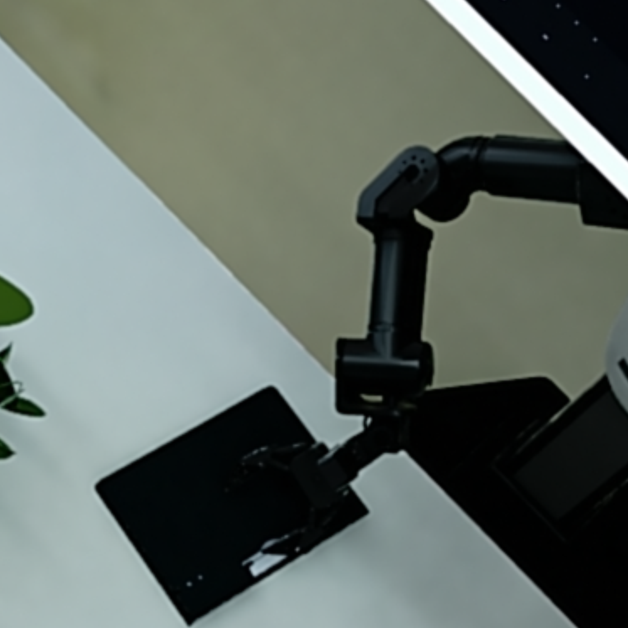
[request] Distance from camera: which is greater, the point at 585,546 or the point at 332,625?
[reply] the point at 585,546
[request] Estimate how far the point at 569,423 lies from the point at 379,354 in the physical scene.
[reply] 0.66 m
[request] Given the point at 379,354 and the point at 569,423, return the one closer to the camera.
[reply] the point at 379,354
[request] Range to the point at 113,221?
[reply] 3.56 m
